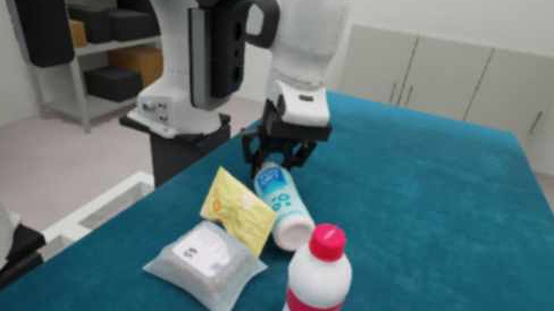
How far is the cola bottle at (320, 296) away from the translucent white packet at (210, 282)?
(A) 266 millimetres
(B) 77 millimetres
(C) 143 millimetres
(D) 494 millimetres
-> (C)
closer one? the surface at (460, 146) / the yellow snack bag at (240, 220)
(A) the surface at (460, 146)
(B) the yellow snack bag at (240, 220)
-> (B)
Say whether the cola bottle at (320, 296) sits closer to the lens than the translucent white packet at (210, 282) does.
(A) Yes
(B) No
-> (A)
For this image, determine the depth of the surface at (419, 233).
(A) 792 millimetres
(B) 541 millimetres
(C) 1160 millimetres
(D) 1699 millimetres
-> (B)
